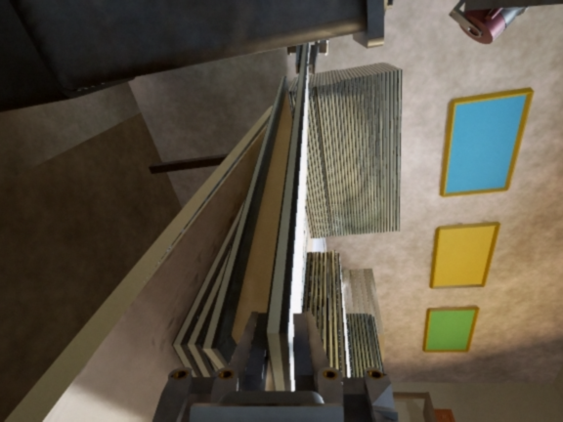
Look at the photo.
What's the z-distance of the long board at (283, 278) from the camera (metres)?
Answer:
0.158 metres
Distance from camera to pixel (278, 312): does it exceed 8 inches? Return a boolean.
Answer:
false
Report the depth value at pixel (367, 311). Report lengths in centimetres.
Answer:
173.5 centimetres
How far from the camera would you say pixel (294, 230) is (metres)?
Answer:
0.185 metres
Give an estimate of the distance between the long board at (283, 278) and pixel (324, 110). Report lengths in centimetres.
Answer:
90.3 centimetres
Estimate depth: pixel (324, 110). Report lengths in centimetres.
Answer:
97.2 centimetres
